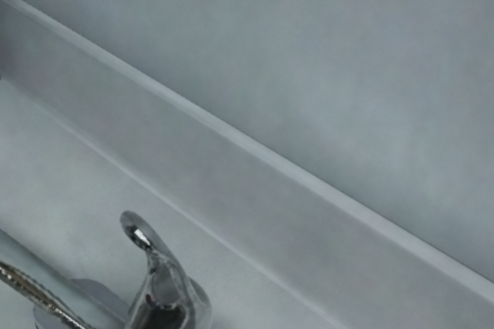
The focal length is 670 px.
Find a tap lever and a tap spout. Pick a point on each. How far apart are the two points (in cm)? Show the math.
Tap lever: at (169, 297), depth ≈ 35.4 cm
Tap spout: at (46, 278), depth ≈ 38.8 cm
Difference in the image plane ≈ 7.7 cm
Depth difference = 38.8 - 35.4 = 3.4 cm
Distance = √(difference in the image plane² + depth difference²) = √(7.7² + 3.4²) = 8.4 cm
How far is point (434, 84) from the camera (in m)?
0.363
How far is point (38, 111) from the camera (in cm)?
69.4
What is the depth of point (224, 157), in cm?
50.6
